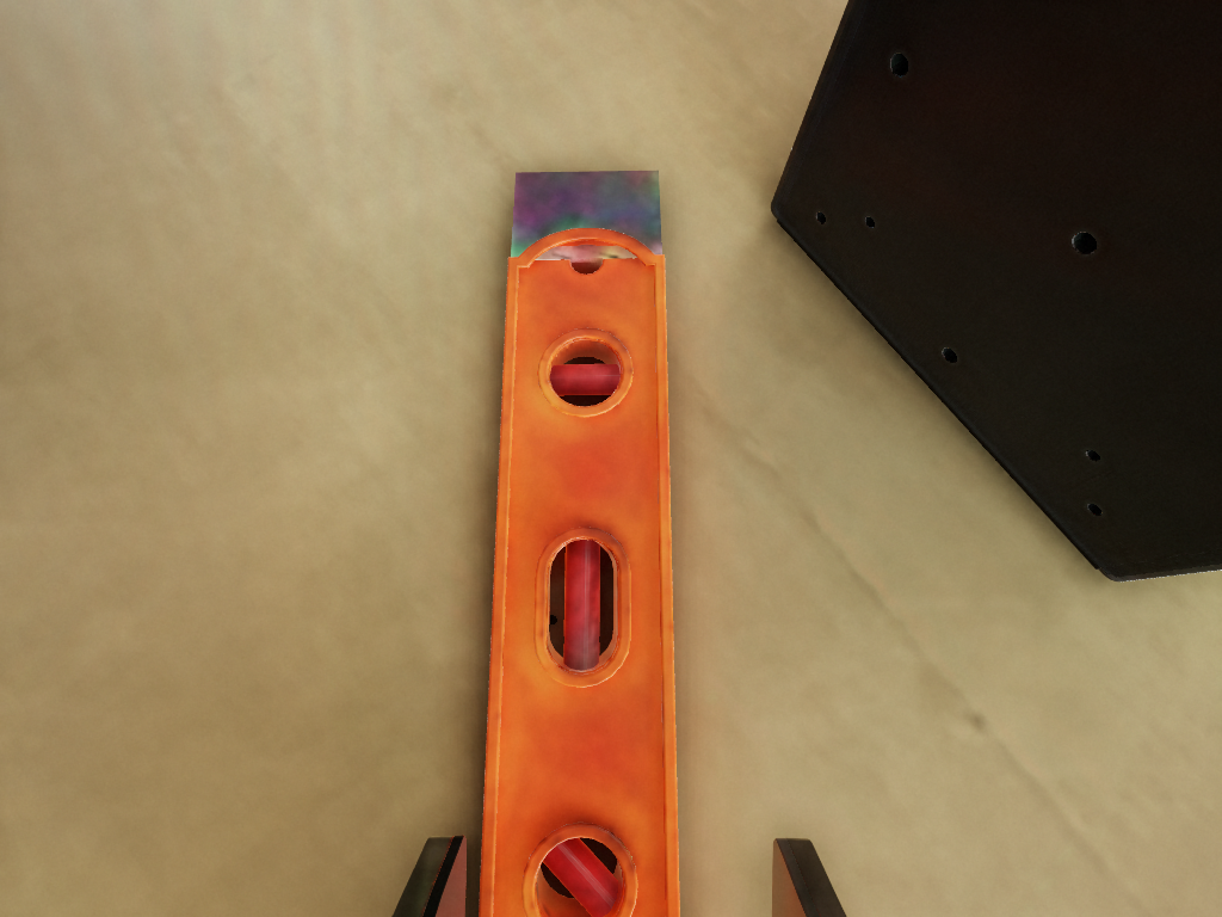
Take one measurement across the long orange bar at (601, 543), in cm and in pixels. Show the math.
Real span ≈ 4.1 cm
Endpoints: (495, 543), (671, 543)
Apparent span = 671 - 495 = 176 px
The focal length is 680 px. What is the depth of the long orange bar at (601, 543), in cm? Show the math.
Distance = focal length · real span / apparent span = 680 · 4.1 / 176 = 15.8 cm
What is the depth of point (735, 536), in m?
0.175
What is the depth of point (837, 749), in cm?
16.2
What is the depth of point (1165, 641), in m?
0.169
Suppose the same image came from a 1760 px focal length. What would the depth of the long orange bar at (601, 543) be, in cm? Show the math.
Distance = focal length · real span / apparent span = 1760 · 4.1 / 176 = 41.0 cm
